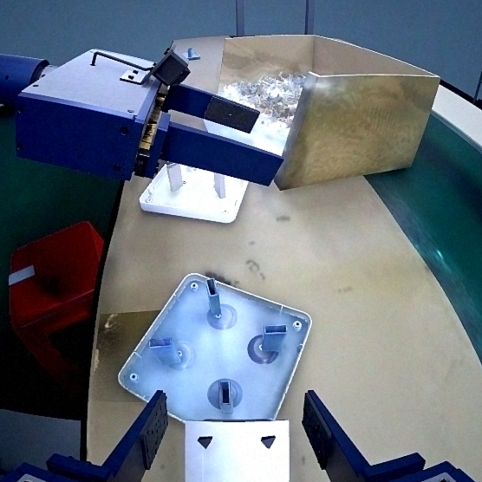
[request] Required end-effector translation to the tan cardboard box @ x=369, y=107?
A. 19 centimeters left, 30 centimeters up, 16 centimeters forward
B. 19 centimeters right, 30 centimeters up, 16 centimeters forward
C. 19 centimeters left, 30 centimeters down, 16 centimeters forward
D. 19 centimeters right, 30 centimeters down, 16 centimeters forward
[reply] B
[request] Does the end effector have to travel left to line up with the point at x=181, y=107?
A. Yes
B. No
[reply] A
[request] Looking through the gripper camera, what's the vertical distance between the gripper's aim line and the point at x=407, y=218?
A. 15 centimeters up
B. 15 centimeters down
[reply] A
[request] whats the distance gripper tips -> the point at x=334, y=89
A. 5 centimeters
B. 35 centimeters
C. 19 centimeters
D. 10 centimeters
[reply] B
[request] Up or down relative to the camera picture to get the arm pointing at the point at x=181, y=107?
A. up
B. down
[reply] A
